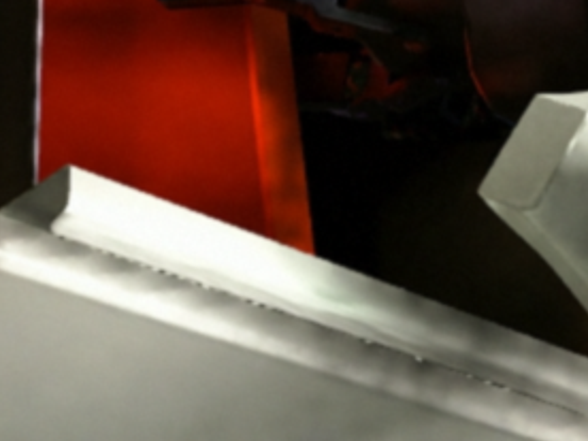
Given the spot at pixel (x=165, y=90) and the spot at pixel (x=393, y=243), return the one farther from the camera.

spot at pixel (x=393, y=243)

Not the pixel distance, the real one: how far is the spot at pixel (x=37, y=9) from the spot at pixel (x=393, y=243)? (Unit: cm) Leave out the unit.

36.3

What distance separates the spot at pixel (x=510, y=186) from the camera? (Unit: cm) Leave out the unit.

52.3

